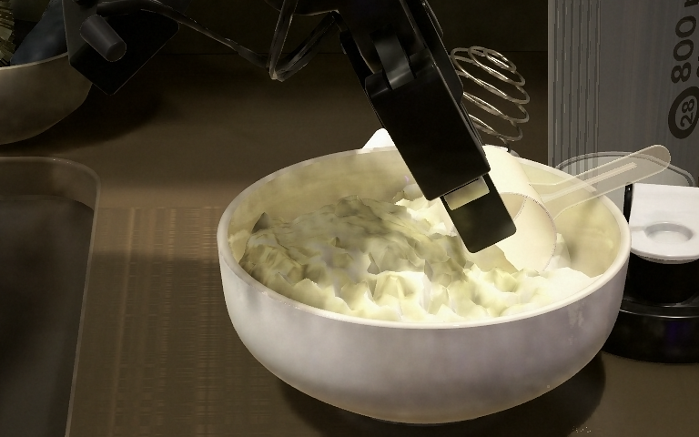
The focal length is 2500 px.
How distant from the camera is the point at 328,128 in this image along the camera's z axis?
1.268 metres

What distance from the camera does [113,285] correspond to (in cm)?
111.0

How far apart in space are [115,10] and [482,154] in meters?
0.158

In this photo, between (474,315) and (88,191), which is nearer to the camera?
(474,315)

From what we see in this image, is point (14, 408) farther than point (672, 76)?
Yes

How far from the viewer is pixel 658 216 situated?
1.063m

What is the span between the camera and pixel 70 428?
99.8 cm

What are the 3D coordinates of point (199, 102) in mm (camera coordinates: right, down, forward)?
(-78, -60, 1297)

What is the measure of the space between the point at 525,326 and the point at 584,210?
0.113m

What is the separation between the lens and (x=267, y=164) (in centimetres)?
122.8

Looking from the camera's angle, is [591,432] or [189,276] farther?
[189,276]

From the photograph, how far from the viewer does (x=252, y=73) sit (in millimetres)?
1333

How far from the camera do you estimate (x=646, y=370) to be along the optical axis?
1.044m

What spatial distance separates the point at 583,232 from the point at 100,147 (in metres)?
0.303

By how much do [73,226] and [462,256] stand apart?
301mm

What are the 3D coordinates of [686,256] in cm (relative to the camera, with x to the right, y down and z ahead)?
(13.9, 1.6, 102.9)

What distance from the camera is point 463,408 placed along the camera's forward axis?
37.65 inches
